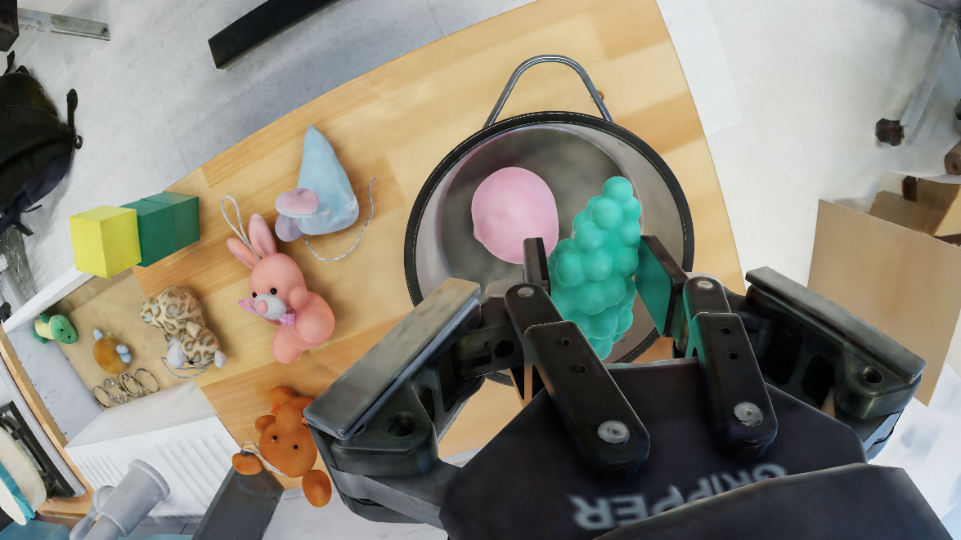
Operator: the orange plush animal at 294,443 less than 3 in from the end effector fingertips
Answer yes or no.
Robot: No
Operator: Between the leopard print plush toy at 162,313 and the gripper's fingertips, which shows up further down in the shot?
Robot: The leopard print plush toy at 162,313
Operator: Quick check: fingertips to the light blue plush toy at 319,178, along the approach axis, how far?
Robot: Approx. 2.3 in
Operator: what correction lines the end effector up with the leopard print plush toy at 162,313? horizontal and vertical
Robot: Left by 10.2 in; down by 2.6 in
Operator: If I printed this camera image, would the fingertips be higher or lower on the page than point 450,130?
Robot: Lower
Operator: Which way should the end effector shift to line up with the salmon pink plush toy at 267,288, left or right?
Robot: Left
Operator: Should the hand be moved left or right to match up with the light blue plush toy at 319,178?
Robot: Left
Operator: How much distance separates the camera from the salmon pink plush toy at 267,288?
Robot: Approx. 8.5 in
